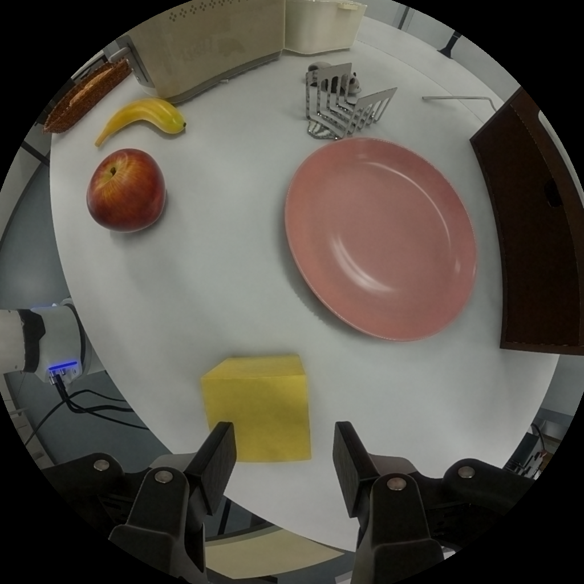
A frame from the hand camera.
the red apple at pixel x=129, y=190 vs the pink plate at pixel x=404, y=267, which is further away The pink plate is the farther one.
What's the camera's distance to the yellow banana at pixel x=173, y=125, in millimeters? About 169 mm.
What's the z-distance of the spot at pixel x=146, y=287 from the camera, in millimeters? Estimated at 171 mm.
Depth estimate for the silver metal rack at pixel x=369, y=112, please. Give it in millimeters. It's about 162 mm away.
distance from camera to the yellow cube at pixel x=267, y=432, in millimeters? The camera is 102 mm from the yellow cube at pixel x=267, y=432.
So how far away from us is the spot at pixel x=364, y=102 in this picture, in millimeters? Somewhere near 137 mm.
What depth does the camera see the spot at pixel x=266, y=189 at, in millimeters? I'd say 184 mm.
